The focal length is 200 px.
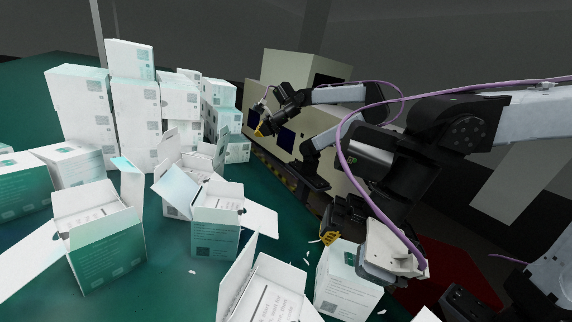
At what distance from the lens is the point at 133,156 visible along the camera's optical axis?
1.855 feet

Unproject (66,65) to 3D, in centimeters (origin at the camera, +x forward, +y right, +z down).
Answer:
(53.8, -59.6, -26.0)

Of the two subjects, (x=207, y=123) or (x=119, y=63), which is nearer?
(x=119, y=63)

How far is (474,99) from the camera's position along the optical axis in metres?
0.209

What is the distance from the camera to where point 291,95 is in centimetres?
72.6

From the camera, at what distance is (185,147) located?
2.096ft

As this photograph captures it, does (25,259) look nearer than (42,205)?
Yes

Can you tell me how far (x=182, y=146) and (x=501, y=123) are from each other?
700mm

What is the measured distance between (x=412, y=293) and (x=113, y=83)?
3.903 feet

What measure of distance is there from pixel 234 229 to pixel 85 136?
0.492m

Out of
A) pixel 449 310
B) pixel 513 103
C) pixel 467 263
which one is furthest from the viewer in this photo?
pixel 467 263

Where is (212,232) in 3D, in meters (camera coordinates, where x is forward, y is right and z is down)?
(0.369, -0.137, 0.134)

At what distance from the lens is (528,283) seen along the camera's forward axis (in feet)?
1.066

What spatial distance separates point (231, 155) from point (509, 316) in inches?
31.02

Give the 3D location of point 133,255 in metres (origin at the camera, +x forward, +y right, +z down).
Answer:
(0.344, -0.264, 0.164)

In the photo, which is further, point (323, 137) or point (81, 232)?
point (323, 137)

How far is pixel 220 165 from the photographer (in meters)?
0.574

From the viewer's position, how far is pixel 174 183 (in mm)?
365

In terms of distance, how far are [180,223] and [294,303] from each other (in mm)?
328

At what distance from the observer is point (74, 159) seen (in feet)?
1.472

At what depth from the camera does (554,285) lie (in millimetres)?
294

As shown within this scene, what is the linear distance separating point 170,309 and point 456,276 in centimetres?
100.0

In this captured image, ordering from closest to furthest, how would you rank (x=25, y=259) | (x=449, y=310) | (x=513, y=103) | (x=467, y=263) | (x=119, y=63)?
(x=513, y=103), (x=25, y=259), (x=449, y=310), (x=119, y=63), (x=467, y=263)
